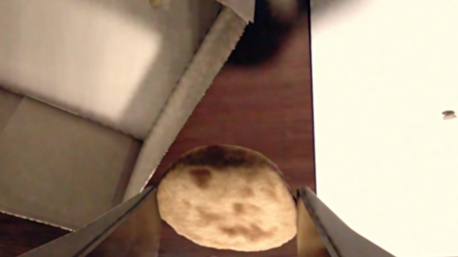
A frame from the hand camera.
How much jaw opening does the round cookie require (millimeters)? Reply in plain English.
That'd be about 35 mm.

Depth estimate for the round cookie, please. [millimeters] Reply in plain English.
The depth is 116 mm.

